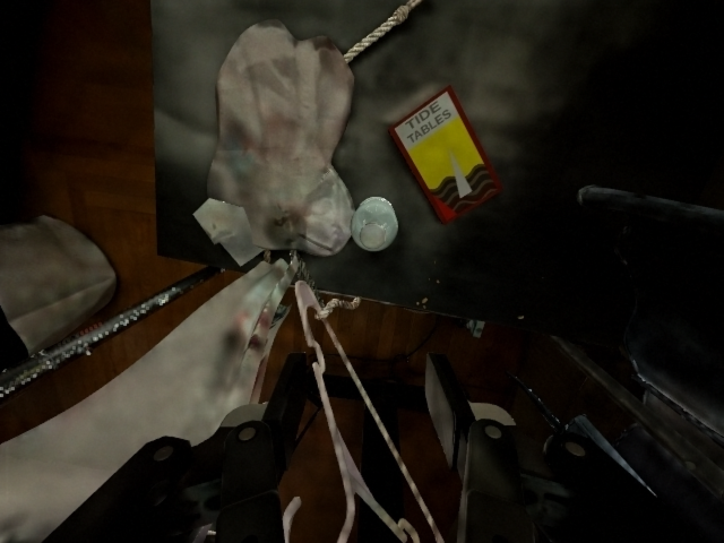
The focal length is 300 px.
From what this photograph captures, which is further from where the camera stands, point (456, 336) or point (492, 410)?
point (456, 336)

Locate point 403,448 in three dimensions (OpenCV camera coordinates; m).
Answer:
(0.176, 0.755, 1.259)

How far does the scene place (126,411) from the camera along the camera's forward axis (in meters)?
0.239

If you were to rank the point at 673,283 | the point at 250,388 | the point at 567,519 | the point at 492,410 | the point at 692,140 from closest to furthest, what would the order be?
1. the point at 567,519
2. the point at 492,410
3. the point at 250,388
4. the point at 673,283
5. the point at 692,140

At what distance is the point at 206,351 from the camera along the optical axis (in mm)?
313

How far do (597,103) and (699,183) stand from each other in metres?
0.219

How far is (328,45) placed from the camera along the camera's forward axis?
1.398 ft

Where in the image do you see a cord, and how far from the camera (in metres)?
[361, 45], 0.433 metres

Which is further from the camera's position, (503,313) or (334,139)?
(503,313)

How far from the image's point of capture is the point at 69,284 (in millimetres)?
927

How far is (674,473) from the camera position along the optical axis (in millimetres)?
388

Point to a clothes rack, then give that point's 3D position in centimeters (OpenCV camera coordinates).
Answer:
(16, 381), at (-30.0, 9.6, 25.6)

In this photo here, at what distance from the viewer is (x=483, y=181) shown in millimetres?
474

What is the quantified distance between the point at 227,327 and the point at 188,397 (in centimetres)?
10.1

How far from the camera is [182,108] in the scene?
481 millimetres

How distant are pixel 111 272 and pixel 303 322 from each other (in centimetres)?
109.1

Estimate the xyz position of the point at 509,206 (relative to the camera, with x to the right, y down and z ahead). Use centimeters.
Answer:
(25.1, -11.0, 50.1)

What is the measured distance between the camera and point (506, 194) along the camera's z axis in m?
0.495

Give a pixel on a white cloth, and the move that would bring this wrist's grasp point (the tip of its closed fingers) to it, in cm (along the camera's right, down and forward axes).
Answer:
(294, 119), offset (-10.3, -26.9, 31.0)

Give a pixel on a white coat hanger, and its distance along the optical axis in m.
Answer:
[304, 299], 0.388 m

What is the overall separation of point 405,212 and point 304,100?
23.2 cm

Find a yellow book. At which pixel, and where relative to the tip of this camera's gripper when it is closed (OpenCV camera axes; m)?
[427,135], offset (0.098, -0.254, 0.327)
